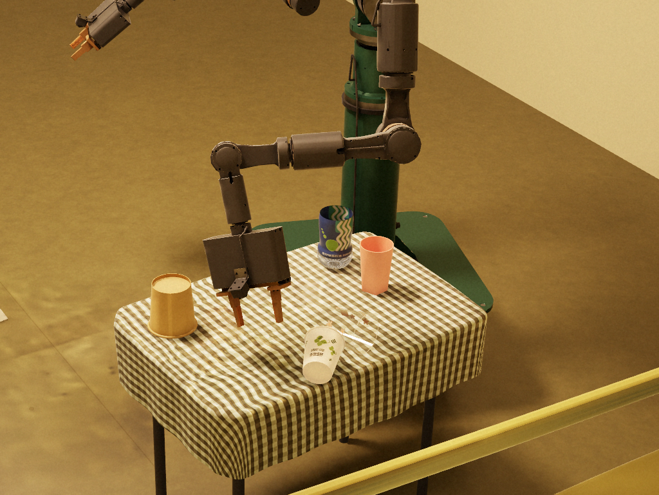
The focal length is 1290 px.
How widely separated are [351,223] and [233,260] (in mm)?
387

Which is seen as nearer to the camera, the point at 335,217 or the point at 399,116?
the point at 399,116

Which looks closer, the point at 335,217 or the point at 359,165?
the point at 335,217

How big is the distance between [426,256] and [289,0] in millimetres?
690

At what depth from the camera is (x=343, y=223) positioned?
249.3 cm

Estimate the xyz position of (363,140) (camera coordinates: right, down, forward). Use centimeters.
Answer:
(5.9, -18.4, 221.9)

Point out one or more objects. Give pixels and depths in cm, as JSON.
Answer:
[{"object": "white paper cup", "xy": [324, 364], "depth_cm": 219.0}, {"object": "brown paper cup", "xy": [167, 312], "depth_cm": 229.7}, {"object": "pink cup", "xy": [371, 275], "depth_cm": 245.1}]

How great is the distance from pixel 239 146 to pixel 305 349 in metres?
0.367

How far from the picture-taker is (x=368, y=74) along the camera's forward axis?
2.746 m

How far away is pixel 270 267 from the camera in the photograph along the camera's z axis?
7.076 feet

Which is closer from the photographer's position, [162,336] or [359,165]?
[162,336]

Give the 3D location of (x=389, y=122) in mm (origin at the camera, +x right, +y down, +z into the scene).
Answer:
(107, -221, 2284)

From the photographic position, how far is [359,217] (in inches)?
114.09

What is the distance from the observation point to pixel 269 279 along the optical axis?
2.163m

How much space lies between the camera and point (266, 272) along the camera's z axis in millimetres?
2163

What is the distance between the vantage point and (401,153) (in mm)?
2225

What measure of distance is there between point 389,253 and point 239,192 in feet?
1.257

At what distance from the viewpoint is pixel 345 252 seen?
252.8 cm
